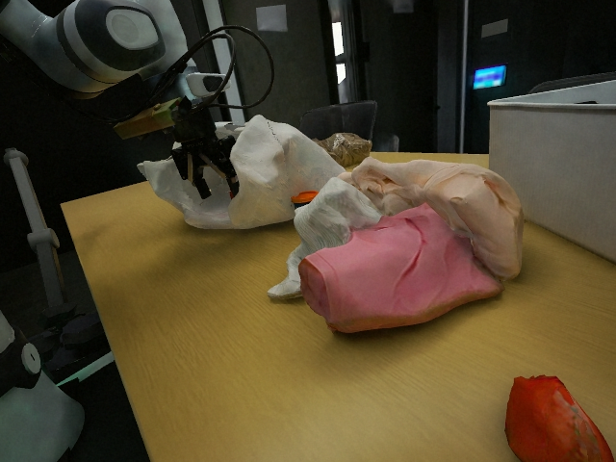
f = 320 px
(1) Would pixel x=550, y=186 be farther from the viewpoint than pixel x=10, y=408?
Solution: yep
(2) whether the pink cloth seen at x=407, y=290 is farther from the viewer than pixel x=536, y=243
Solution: nope
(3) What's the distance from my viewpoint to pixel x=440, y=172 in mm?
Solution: In this image, the depth of pixel x=440, y=172 is roughly 360 mm.
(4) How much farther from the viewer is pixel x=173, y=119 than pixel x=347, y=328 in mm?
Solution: The distance from the camera to pixel x=173, y=119 minus the distance to pixel x=347, y=328 comes out to 153 mm.
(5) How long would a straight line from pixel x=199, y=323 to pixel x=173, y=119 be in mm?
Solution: Measured point to point, pixel x=199, y=323 and pixel x=173, y=119 are 276 mm apart.
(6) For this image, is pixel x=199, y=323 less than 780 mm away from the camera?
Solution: yep
